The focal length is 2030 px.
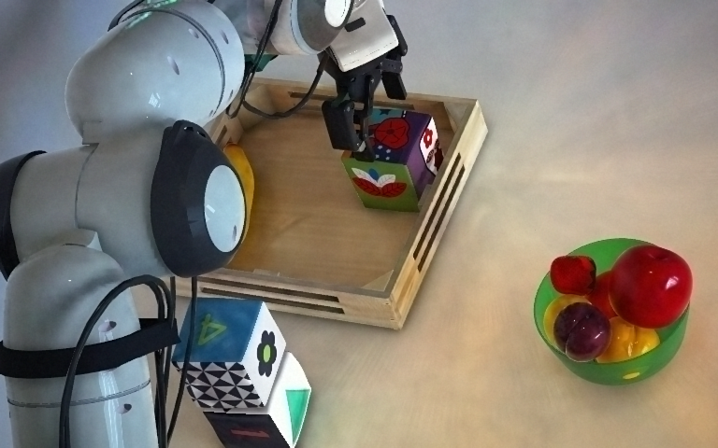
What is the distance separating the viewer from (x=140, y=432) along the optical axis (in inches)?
60.48

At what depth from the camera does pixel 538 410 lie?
2003mm

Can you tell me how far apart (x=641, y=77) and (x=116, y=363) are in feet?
3.062

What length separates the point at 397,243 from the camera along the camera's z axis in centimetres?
218.7

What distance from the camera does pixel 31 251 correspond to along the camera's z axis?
1.573 metres

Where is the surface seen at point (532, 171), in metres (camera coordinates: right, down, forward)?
(0.189, -0.058, 2.210)

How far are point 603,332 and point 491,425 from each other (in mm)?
177

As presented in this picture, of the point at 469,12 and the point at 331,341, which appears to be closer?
the point at 331,341

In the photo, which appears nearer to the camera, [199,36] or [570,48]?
[199,36]

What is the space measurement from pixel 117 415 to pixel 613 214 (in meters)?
0.782

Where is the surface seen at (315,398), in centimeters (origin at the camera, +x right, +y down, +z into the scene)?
(-4.5, 18.0, 208.8)

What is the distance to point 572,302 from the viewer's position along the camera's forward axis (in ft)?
6.387

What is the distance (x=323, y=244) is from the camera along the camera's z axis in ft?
7.270

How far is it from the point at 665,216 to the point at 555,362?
0.210 metres

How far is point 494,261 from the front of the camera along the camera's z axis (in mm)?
2142

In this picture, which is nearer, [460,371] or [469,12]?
[460,371]

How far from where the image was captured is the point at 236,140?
7.712 ft
